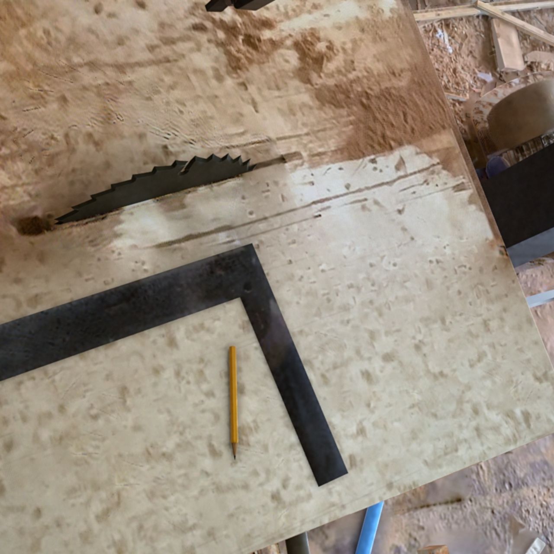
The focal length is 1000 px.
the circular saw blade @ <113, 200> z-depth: 101.8 cm
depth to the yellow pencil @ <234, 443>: 101.4 cm
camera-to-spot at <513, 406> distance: 116.9 cm
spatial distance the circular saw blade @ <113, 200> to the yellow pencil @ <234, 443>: 27.8 cm
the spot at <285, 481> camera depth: 103.1 cm
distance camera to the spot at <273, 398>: 105.2 cm
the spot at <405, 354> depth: 113.1 cm
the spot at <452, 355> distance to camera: 115.5 cm
